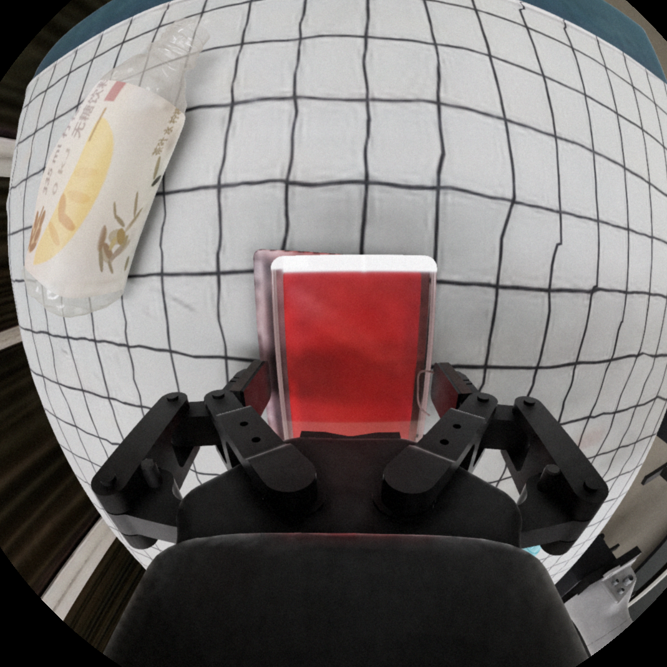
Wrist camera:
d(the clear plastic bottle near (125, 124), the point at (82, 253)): 6 cm
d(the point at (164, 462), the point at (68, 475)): 67 cm
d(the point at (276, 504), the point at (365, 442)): 3 cm
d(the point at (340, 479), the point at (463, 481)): 3 cm
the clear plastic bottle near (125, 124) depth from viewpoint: 8 cm
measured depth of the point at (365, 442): 8 cm
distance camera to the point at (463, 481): 6 cm
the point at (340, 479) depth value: 7 cm
